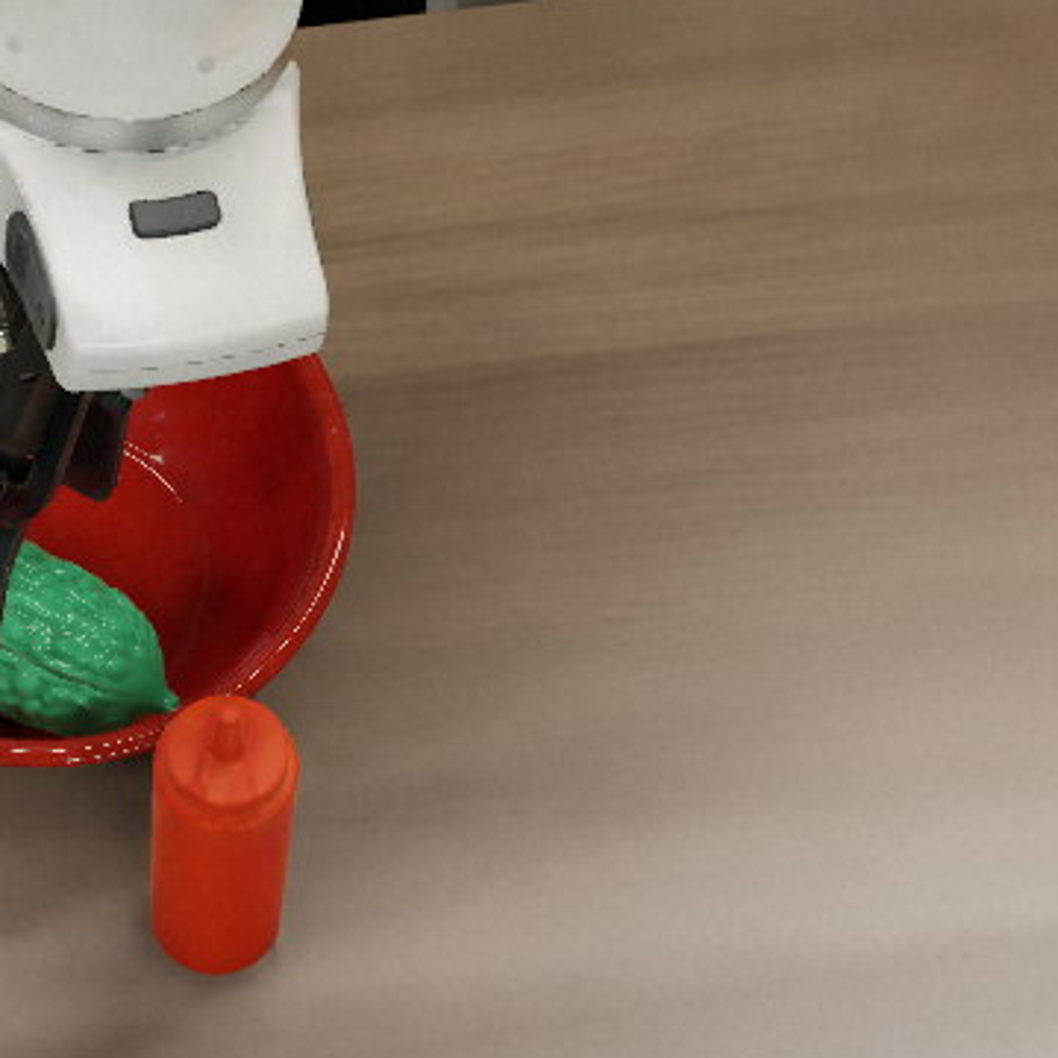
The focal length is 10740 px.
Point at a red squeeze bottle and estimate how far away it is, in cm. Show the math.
Position in the image: (207, 812)
Edges: (153, 834), (290, 837)
Size in pixels = √((290 - 153)² + (837 - 834)²) = 137 px
Real size ≈ 3.3 cm
Distance = focal length · real size / size in pixels = 10740 · 3.3 / 137 = 258.7 cm
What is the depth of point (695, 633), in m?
2.717
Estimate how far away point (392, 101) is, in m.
2.796
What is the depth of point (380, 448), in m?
2.745
